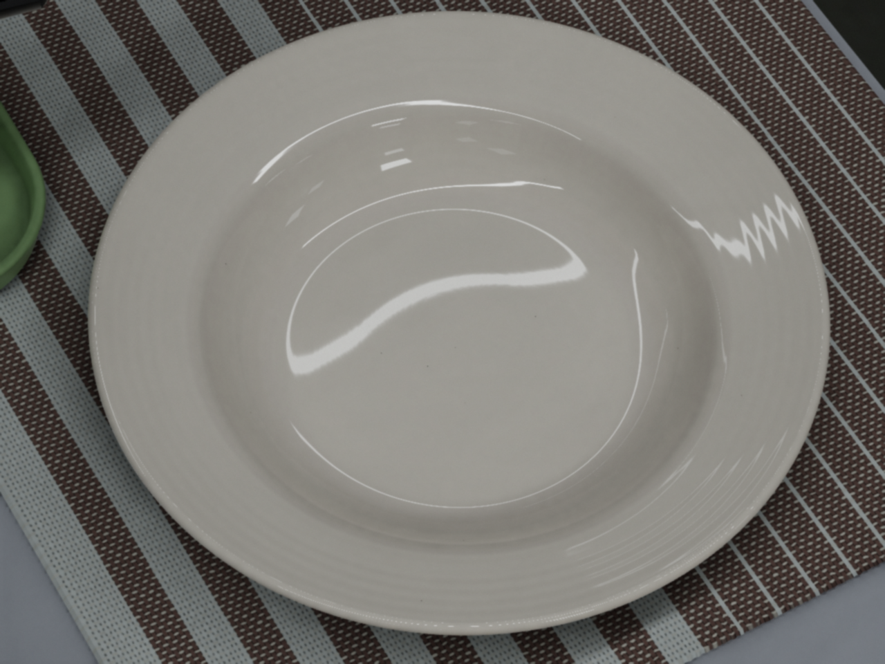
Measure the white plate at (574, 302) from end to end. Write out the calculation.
Actual span ~ 21.4 cm
Edge pixels: (87, 323), (830, 323)
Span in pixels = 830 - 87 = 743 px
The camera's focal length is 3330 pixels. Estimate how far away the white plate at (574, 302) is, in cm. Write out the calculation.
Depth = focal length * actual span / span in pixels = 3330 * 21.4 / 743 = 95.9 cm
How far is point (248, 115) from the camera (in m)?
0.998
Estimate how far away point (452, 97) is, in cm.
100.9
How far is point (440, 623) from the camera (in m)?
0.902
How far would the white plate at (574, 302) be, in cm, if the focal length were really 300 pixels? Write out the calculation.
Depth = focal length * actual span / span in pixels = 300 * 21.4 / 743 = 8.6 cm
